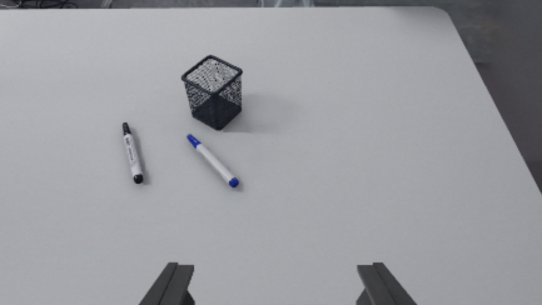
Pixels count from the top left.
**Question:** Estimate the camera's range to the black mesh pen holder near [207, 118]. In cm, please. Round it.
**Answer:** Roughly 74 cm from the viewpoint.

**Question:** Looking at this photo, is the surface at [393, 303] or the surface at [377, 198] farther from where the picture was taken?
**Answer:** The surface at [377, 198] sits farther back.

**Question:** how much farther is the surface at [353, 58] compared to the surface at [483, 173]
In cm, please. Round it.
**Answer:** My estimate is 19 cm.

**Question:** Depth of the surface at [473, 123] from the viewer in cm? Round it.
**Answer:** About 76 cm from the camera.

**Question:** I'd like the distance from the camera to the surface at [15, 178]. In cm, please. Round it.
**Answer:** 68 cm or so.

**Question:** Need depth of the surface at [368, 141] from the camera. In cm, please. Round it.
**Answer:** 73 cm, roughly.

